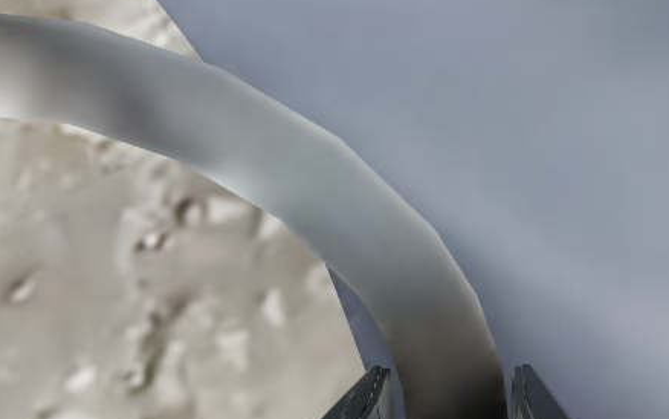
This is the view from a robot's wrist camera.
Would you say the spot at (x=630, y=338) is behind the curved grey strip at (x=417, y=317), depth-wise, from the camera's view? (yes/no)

Yes

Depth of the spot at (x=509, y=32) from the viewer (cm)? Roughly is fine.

20 centimetres

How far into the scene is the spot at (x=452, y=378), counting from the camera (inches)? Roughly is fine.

6 inches

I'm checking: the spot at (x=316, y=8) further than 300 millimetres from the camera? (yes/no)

No

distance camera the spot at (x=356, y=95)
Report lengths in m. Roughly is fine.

0.20 metres

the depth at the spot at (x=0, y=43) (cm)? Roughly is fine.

16 centimetres

